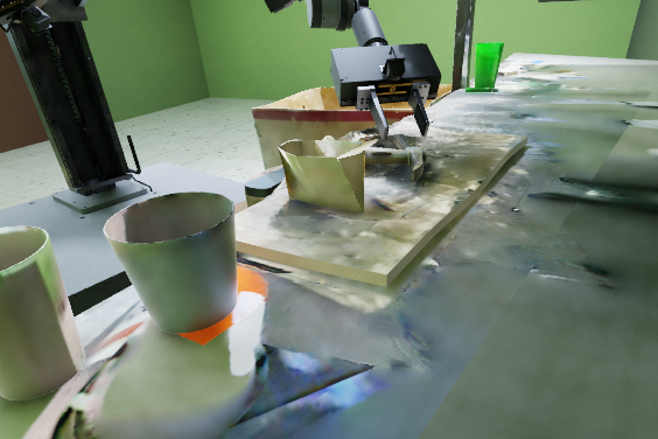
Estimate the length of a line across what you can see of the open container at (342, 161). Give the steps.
Real size ≈ 8.9 cm
Edge pixels: (282, 161), (363, 175)
Apparent size = √((363 - 282)² + (175 - 161)²) = 82 px
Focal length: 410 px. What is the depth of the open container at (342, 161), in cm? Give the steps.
Depth = focal length × real size / apparent size = 410 × 8.9 / 82 = 44.5 cm
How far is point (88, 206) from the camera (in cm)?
101.2
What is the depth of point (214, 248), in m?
0.271
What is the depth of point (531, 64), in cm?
148.8
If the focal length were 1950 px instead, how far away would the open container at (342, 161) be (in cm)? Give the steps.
Depth = focal length × real size / apparent size = 1950 × 8.9 / 82 = 211.6 cm
